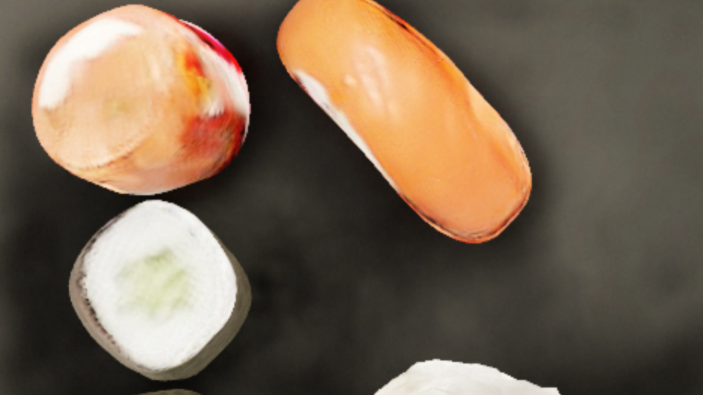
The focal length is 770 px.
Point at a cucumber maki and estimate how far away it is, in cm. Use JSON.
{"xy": [174, 310], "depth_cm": 14.2}
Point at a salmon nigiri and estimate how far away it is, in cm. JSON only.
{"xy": [491, 185], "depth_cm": 15.4}
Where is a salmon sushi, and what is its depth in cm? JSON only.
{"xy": [191, 117], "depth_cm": 14.7}
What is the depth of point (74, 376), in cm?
17.9
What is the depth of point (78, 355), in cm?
17.9
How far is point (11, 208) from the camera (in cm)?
17.7
